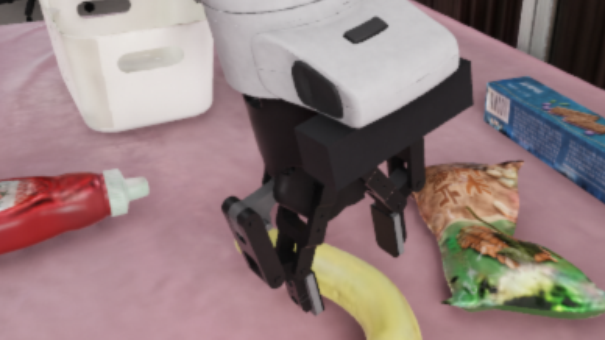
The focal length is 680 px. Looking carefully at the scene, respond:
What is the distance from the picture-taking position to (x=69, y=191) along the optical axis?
0.547 metres

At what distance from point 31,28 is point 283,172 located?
33.33 inches

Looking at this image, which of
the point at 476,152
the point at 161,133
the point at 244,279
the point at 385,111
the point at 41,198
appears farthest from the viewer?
the point at 161,133

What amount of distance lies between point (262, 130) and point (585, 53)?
668 millimetres

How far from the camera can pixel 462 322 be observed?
45.8 centimetres

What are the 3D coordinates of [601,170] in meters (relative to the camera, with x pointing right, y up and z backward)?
(0.256, -0.001, -0.582)

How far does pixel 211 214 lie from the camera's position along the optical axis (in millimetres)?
585

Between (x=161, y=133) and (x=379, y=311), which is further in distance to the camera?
(x=161, y=133)

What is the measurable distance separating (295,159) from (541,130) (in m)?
0.368

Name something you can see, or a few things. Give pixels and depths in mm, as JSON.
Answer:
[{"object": "yellow banana", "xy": [375, 308], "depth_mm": 425}, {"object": "white basket", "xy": [137, 77], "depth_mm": 707}]

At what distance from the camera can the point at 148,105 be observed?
72.9 cm

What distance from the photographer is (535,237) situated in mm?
543

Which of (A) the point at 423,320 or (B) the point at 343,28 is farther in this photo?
(A) the point at 423,320

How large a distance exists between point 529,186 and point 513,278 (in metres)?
0.180

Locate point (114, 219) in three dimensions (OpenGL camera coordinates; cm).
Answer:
(-16.0, -4.2, -58.2)

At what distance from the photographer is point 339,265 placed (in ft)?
1.515

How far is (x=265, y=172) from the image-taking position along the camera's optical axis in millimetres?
389

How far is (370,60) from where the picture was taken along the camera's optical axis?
0.967 feet
